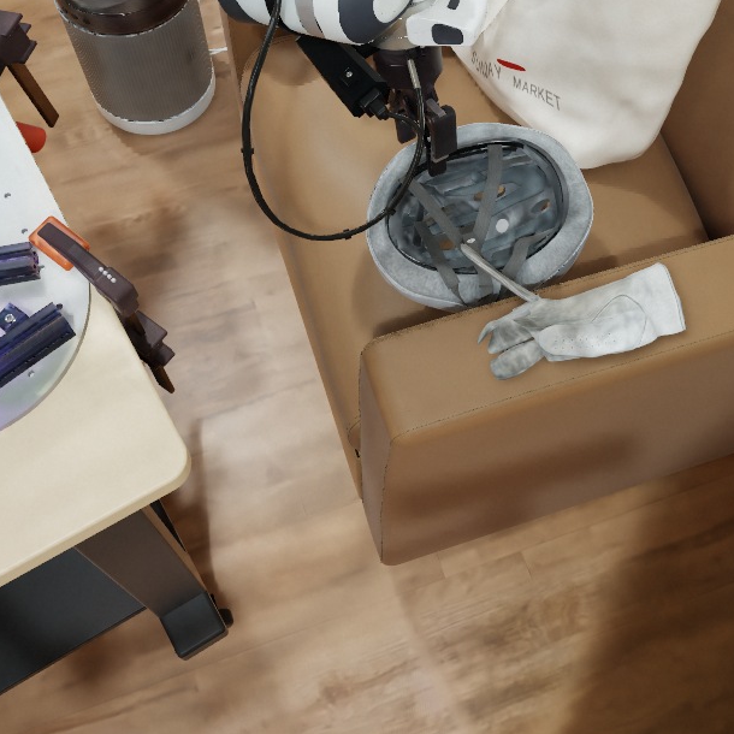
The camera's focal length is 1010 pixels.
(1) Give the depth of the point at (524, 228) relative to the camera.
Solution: The camera depth at the point at (524, 228) is 116.6 centimeters.
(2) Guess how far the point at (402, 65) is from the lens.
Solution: From where the picture was taken, the point at (402, 65) is about 100.4 centimeters away.
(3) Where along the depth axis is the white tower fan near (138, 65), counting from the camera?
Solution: The white tower fan near (138, 65) is at a depth of 164.7 centimeters.
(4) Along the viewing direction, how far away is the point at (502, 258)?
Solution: The estimated depth of the point at (502, 258) from the camera is 116.0 centimeters.
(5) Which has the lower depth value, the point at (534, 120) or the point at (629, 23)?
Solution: In the comparison between the point at (534, 120) and the point at (629, 23), the closer to the camera is the point at (629, 23).
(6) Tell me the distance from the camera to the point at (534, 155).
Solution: The point at (534, 155) appears at a camera distance of 111.5 centimeters.
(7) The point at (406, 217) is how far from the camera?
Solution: The camera sees the point at (406, 217) at a depth of 116.1 centimeters.
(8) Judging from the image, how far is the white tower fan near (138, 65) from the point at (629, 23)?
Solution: The direct distance between the white tower fan near (138, 65) and the point at (629, 23) works out to 89.5 centimeters.
